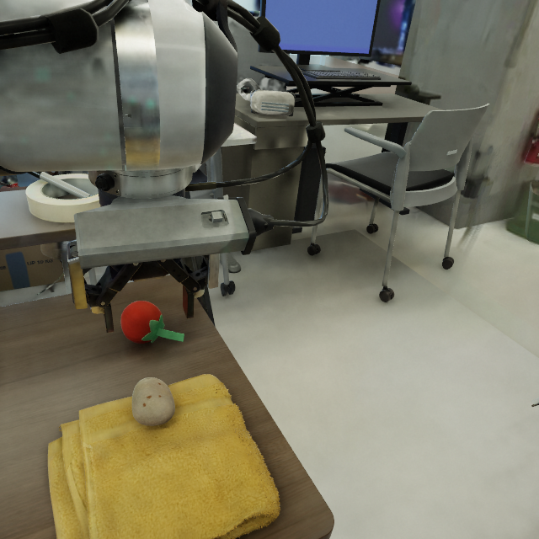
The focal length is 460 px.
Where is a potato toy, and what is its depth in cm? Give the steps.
Location: (152, 410)
Edge pixels: (153, 377), (153, 425)
Size in pixels = 425 - 377 = 48 px
Real size ≈ 4.8 cm
Depth = focal length * real size / size in pixels = 460 * 4.8 / 48 = 46.0 cm
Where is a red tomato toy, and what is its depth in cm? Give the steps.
Location: (139, 328)
Edge pixels: (152, 303), (152, 343)
Size in pixels = 343 - 303 = 40 px
Real size ≈ 5.2 cm
Depth = focal length * real size / size in pixels = 460 * 5.2 / 40 = 59.8 cm
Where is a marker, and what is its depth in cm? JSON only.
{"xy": [66, 188], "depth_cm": 60.8}
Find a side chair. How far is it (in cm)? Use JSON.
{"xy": [455, 130], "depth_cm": 177.4}
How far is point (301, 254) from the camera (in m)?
2.288
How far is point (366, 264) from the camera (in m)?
2.265
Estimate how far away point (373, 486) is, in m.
1.232
